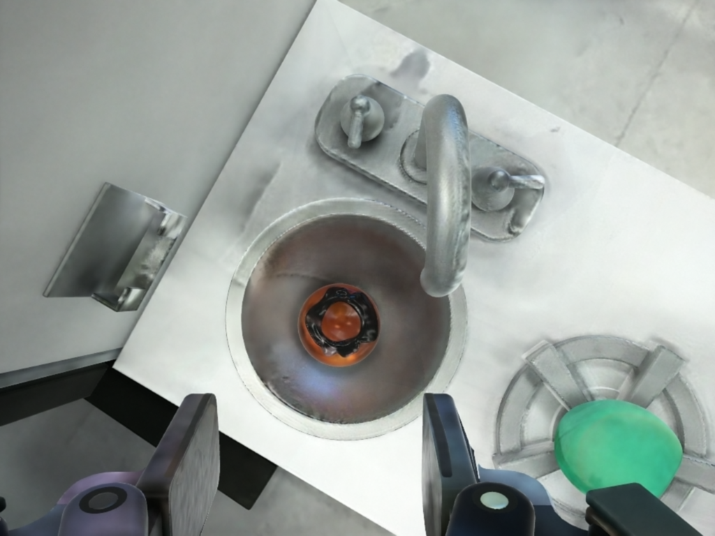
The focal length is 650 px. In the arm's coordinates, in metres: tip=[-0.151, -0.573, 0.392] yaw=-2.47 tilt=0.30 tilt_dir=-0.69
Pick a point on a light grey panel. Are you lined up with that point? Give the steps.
Light grey panel: pixel (75, 363)
Where the gripper would land: (373, 334)
Error right in the picture ≈ -0.178 m
Error up in the picture ≈ -0.013 m
Picture right, in the arm's axes = (cos(yaw), sin(yaw)) = (cos(-2.47), sin(-2.47)) = (-0.783, -0.622)
Picture up, in the arm's axes = (-sin(yaw), cos(yaw)) = (0.622, -0.783)
Move = error right × picture right + error up × picture up = -0.178 × (-0.783, -0.622) + (-0.013) × (0.622, -0.783) = (0.131, 0.121) m
Target = tip + move = (-0.151, -0.573) + (0.131, 0.121) = (-0.020, -0.452) m
Distance to move = √(0.131² + 0.121²) = 0.178 m
Lined up (within 0.02 m)? 0.178 ≥ 0.02, so no
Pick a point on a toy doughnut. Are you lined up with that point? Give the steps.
Toy doughnut: pixel (330, 319)
Where the gripper would land: (373, 334)
Error right in the picture ≈ -0.031 m
Error up in the picture ≈ 0.011 m
Picture right, in the arm's axes = (cos(yaw), sin(yaw)) = (cos(-2.47), sin(-2.47)) = (-0.783, -0.622)
Picture up, in the arm's axes = (-sin(yaw), cos(yaw)) = (0.622, -0.783)
Move = error right × picture right + error up × picture up = -0.031 × (-0.783, -0.622) + 0.011 × (0.622, -0.783) = (0.031, 0.011) m
Target = tip + move = (-0.151, -0.573) + (0.031, 0.011) = (-0.120, -0.562) m
Distance to move = √(0.031² + 0.011²) = 0.033 m
Lined up (within 0.02 m)? 0.033 ≥ 0.02, so no
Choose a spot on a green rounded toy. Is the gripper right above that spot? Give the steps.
Green rounded toy: pixel (593, 433)
Where the gripper would land: (373, 334)
Error right in the picture ≈ 0.129 m
Error up in the picture ≈ -0.049 m
Picture right, in the arm's axes = (cos(yaw), sin(yaw)) = (cos(-2.47), sin(-2.47)) = (-0.783, -0.622)
Picture up, in the arm's axes = (-sin(yaw), cos(yaw)) = (0.622, -0.783)
Move = error right × picture right + error up × picture up = 0.129 × (-0.783, -0.622) + (-0.049) × (0.622, -0.783) = (-0.131, -0.042) m
Target = tip + move = (-0.151, -0.573) + (-0.131, -0.042) = (-0.282, -0.615) m
Distance to move = √((-0.131)² + (-0.042)²) = 0.138 m
Lined up (within 0.02 m)? 0.138 ≥ 0.02, so no
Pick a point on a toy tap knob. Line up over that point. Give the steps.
Toy tap knob: pixel (497, 195)
Where the gripper would land: (373, 334)
Error right in the picture ≈ 0.078 m
Error up in the picture ≈ 0.090 m
Picture right, in the arm's axes = (cos(yaw), sin(yaw)) = (cos(-2.47), sin(-2.47)) = (-0.783, -0.622)
Picture up, in the arm's axes = (-sin(yaw), cos(yaw)) = (0.622, -0.783)
Move = error right × picture right + error up × picture up = 0.078 × (-0.783, -0.622) + 0.090 × (0.622, -0.783) = (-0.005, -0.119) m
Target = tip + move = (-0.151, -0.573) + (-0.005, -0.119) = (-0.156, -0.692) m
Distance to move = √((-0.005)² + (-0.119)²) = 0.119 m
Lined up before the move (within 0.02 m)? 0.119 ≥ 0.02, so no
